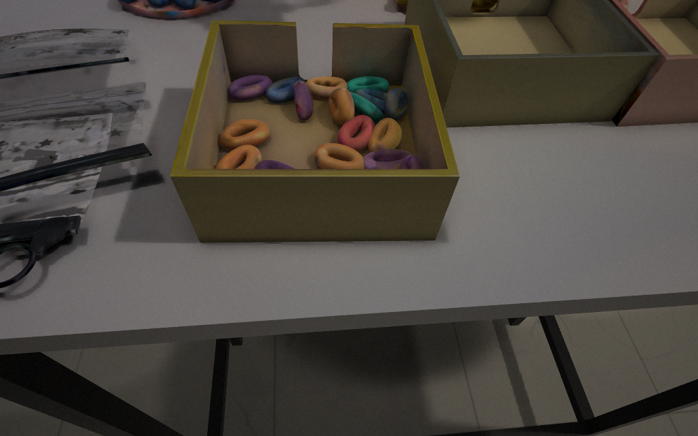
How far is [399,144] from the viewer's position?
23.6 cm

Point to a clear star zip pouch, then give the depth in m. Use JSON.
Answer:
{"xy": [69, 51], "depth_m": 0.238}

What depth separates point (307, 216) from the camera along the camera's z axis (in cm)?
19.0

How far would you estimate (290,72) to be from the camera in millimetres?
256

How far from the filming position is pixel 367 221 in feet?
0.639

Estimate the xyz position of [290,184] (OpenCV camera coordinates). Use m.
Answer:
(-0.024, -0.014, 0.171)

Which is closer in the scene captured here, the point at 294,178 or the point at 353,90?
the point at 294,178

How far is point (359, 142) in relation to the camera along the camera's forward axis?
22.5cm

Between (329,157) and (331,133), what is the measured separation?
0.092 feet

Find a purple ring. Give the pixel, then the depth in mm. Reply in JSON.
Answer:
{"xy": [249, 92], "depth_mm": 246}

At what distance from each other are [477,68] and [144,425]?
1.940ft

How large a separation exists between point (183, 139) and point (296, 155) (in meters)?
0.065

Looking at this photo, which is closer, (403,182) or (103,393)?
(403,182)

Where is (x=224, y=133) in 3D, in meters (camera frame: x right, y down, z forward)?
(-0.066, -0.045, 0.223)

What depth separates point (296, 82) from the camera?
24.3 centimetres

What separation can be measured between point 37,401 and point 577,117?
48.5 centimetres

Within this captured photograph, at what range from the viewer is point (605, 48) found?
0.880ft

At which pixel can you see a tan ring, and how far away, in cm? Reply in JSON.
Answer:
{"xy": [391, 140], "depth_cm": 22.6}

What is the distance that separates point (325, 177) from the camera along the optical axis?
169mm

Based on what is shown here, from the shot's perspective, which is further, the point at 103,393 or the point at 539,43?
the point at 103,393
